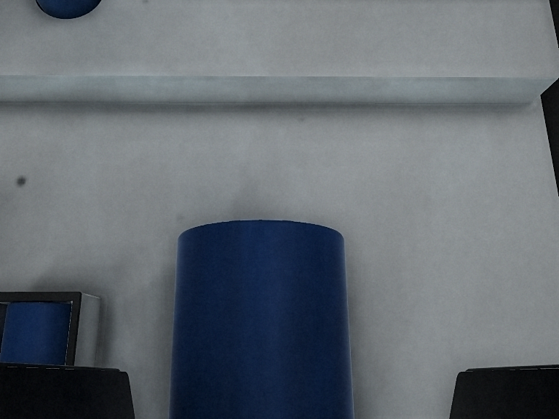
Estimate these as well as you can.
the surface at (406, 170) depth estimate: 4.6 inches.
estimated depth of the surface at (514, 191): 4.6 inches.
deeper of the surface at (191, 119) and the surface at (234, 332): The surface at (191, 119).
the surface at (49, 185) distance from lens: 4.5 inches.
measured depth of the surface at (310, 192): 4.5 inches.
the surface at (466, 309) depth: 4.2 inches.
